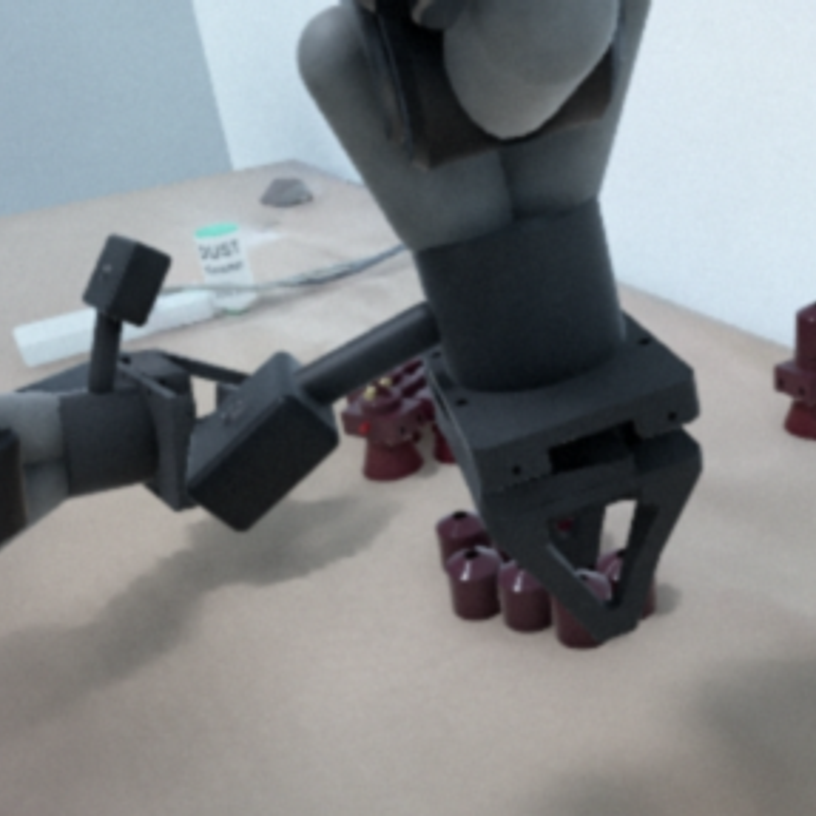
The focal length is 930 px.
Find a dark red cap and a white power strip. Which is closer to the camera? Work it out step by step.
Dark red cap: pixel (476, 592), depth: about 47.6 cm
White power strip: pixel (44, 334), depth: about 95.8 cm
Depths: 47.6 < 95.8
Closer: dark red cap
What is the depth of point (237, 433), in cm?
25.8
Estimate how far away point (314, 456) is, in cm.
26.2
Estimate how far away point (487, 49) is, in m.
0.17
